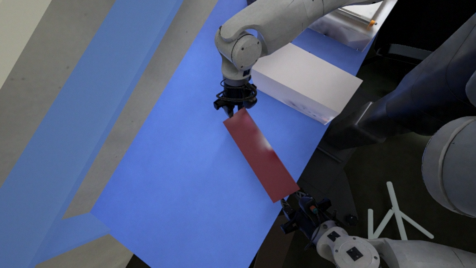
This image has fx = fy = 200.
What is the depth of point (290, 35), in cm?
44.7
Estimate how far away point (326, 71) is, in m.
0.559
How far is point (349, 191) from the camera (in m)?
1.233
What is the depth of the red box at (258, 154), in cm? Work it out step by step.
Real size ≈ 29.6 cm
Edge pixels: (233, 115), (286, 196)
Size in the image = √((286 − 233)² + (196 − 115)²) = 97 px
Distance = focal length × real size / size in the image = 200 × 29.6 / 97 = 61.0 cm
